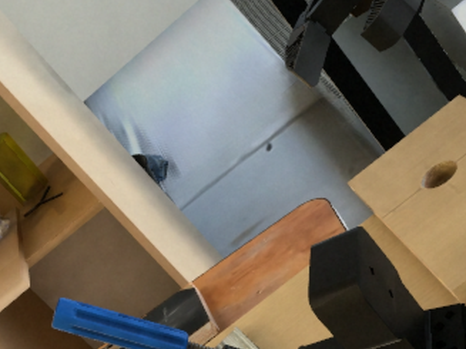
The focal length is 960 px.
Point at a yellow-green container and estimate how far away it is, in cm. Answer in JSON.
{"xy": [33, 180], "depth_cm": 205.3}
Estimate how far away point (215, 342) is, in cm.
99.2
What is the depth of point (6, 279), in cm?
178.0
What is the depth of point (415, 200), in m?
0.894
